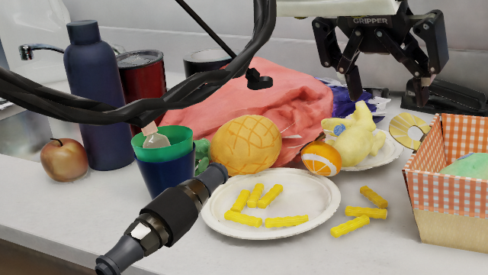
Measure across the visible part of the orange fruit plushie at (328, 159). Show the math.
Real span ≈ 5.5 cm
Edge pixels: (312, 141), (339, 171)
Span in the image = sqrt((339 - 312)^2 + (171 - 141)^2) = 40 px
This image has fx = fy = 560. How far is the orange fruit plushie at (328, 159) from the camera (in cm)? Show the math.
Distance from the camera = focal length * real span / span in the image = 560 * 5.5 / 40 = 77.0 cm
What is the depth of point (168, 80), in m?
1.298
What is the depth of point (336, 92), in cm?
100.1
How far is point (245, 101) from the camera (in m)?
0.872
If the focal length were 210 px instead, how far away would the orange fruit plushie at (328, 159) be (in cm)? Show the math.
Distance from the camera = focal length * real span / span in the image = 210 * 5.5 / 40 = 28.9 cm
